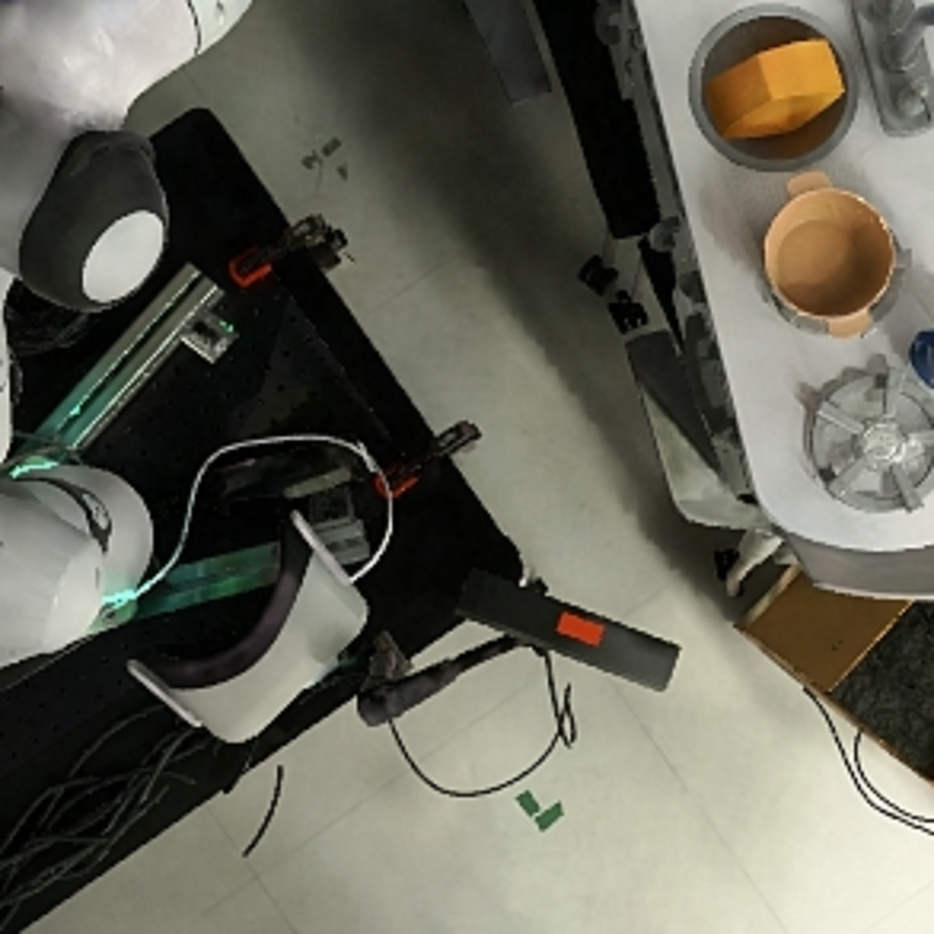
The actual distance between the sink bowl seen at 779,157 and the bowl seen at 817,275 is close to 0.5 ft.
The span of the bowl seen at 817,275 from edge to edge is 0.4 ft.
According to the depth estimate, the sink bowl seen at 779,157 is 4.9 ft from the camera.
